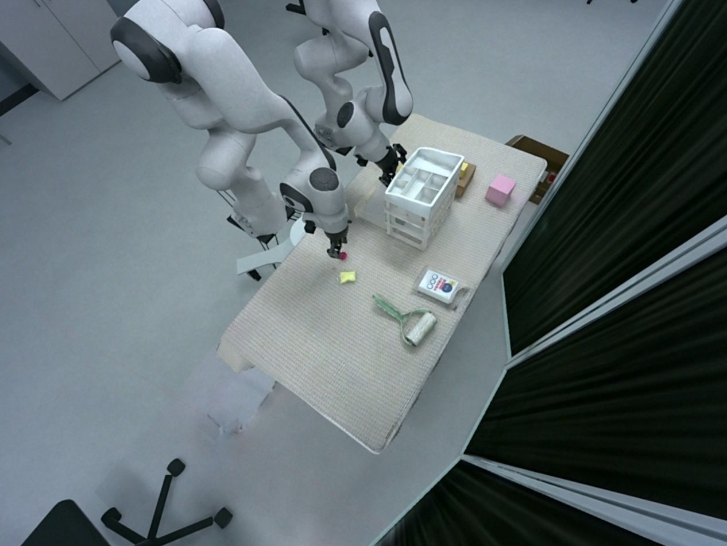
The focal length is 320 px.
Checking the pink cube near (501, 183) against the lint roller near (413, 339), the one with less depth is the lint roller.
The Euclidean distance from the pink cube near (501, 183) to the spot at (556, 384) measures 66.2 centimeters.
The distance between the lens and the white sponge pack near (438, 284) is 100.9 centimeters.
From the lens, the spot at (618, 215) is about 84.1 centimeters away.
